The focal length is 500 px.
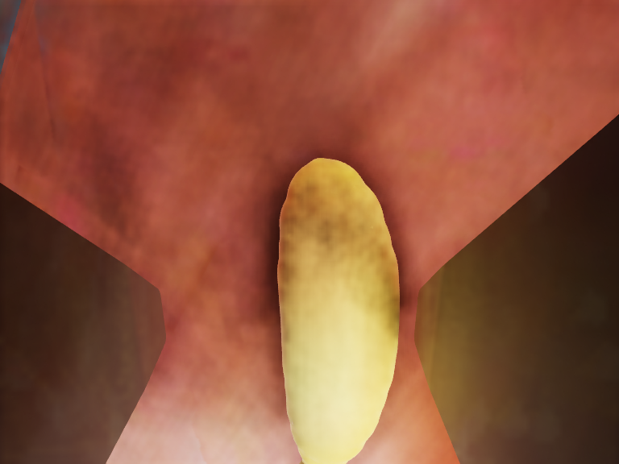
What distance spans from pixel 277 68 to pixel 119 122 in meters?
0.04

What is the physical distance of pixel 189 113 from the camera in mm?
106

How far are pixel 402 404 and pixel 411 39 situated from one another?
0.248 ft

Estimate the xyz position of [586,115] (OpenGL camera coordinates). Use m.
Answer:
(0.049, 0.020, -0.088)

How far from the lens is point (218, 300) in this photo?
0.12 m

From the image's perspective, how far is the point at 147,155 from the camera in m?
0.11

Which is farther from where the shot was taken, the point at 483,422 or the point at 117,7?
the point at 117,7

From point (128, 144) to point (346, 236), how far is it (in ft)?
0.19

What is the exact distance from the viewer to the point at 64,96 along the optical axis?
0.367 feet

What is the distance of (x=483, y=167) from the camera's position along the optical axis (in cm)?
9.5

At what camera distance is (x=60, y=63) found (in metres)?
0.11

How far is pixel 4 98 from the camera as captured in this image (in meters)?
0.12

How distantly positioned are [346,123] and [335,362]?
1.79 inches

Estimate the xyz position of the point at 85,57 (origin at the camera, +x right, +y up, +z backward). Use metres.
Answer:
(-0.048, 0.038, -0.108)

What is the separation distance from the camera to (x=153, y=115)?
0.11m

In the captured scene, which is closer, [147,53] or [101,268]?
[101,268]
